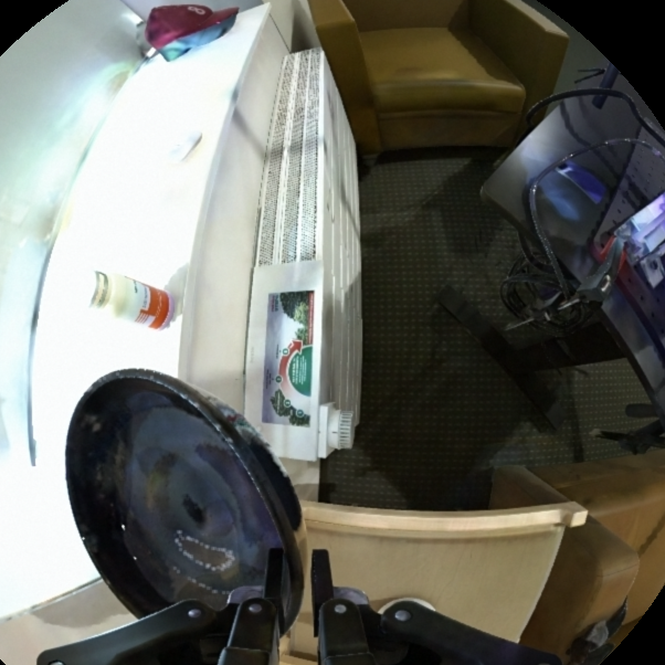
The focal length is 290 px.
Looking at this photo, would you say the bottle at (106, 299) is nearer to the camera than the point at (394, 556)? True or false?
true

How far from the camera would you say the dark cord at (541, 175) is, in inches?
It's about 9.5 in away.

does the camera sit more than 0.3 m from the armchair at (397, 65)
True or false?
true

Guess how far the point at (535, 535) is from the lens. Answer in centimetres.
Around 23.5 cm.

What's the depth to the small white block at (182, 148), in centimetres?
I'd say 32.2 cm.

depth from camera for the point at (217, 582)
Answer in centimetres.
It's roughly 13.9 cm from the lens.

